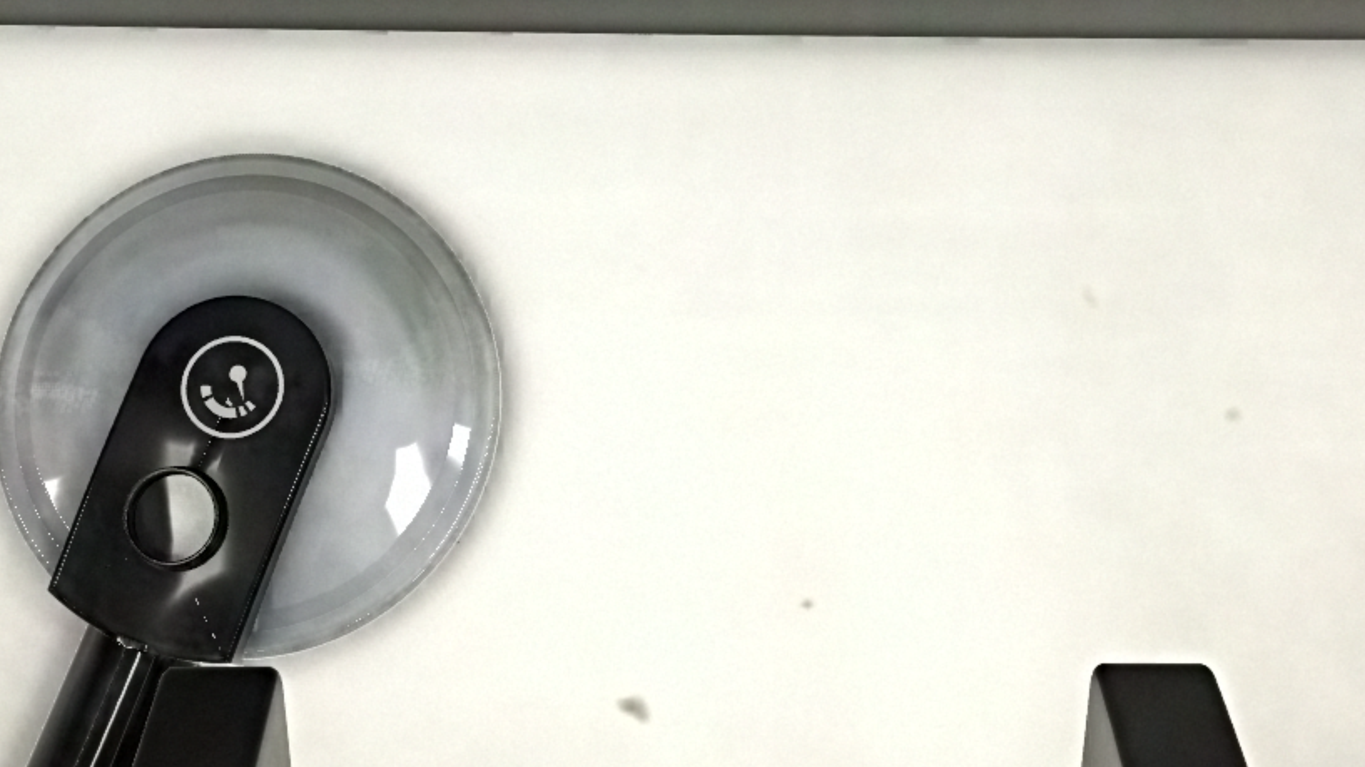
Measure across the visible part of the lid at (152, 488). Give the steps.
Physical span ~ 11.3 cm
Opposite edges: (6, 331), (305, 651)
Apparent span = sqrt((305 - 6)**2 + (651 - 331)**2) = 438 px
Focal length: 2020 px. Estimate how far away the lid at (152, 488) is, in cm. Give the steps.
Distance = focal length * physical span / apparent span = 2020 * 11.3 / 438 = 52.1 cm
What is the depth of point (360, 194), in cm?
53.0
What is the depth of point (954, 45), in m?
0.55
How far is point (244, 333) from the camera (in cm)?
50.3
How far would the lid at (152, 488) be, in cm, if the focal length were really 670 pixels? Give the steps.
Distance = focal length * physical span / apparent span = 670 * 11.3 / 438 = 17.3 cm
